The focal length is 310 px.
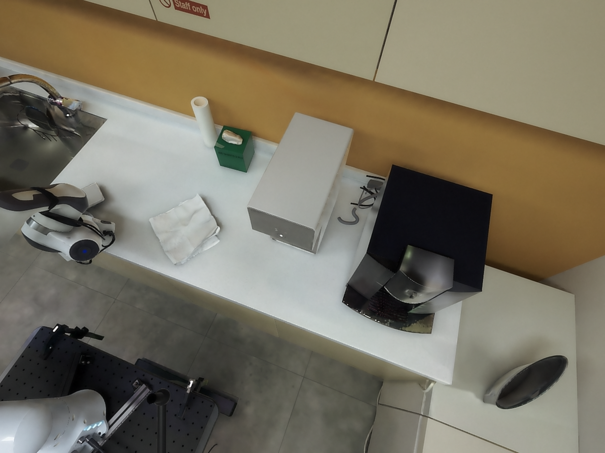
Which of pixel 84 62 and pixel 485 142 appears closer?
pixel 485 142

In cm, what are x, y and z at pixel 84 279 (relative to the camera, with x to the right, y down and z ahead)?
(-131.3, 32.1, 189.5)

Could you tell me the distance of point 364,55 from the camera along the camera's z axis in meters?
0.491

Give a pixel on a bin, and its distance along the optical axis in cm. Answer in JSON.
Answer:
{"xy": [505, 388], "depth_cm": 105.3}

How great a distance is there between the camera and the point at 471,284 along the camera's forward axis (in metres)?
0.745

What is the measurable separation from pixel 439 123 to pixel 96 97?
1.425 meters

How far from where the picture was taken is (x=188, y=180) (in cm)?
122.0

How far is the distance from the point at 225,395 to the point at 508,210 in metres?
1.566

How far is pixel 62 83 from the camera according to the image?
55.28 inches

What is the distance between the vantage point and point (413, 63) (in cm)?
47.5

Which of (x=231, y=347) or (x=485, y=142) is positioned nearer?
(x=485, y=142)

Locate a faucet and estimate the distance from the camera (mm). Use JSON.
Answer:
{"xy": [56, 98], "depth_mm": 1292}

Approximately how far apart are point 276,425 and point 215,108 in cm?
153.5

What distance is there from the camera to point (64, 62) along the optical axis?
1.291 metres

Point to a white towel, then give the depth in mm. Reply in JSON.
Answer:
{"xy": [183, 236], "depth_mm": 1106}

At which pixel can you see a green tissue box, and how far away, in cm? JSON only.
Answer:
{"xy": [224, 150], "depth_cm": 115.3}

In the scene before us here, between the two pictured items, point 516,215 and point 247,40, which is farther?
point 516,215

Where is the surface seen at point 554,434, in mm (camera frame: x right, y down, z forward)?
(802, 663, 1000)

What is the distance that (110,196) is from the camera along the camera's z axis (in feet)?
3.866

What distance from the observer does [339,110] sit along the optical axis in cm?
100.2

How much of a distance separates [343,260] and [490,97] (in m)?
0.710

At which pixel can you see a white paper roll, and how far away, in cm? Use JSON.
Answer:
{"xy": [200, 110], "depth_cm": 111.1}

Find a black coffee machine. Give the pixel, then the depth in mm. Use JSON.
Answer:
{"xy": [436, 255], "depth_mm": 750}
